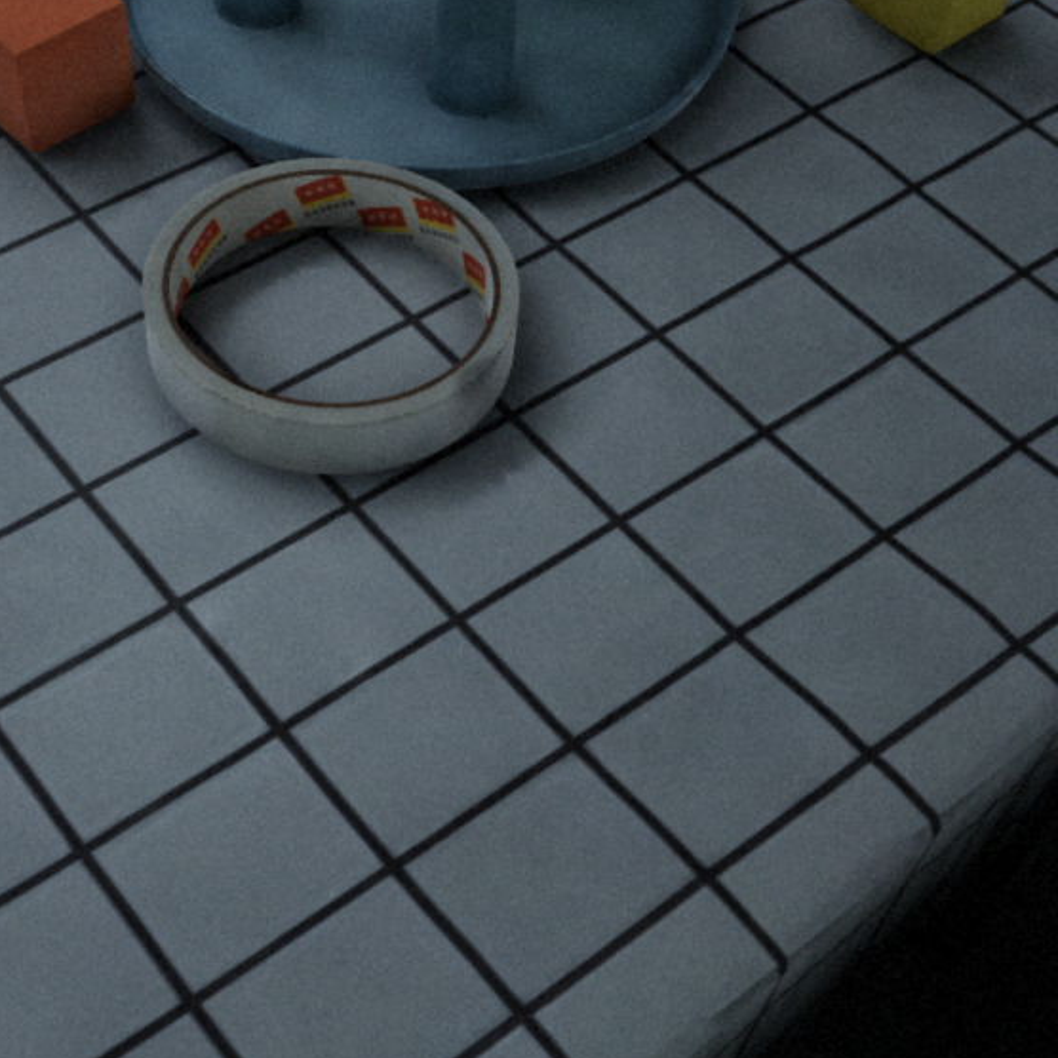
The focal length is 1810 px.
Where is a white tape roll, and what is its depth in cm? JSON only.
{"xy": [305, 432], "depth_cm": 40.7}
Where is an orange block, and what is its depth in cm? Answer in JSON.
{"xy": [54, 63], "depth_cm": 46.1}
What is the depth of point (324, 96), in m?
0.496
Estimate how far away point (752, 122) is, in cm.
50.5
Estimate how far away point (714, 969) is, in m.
0.346
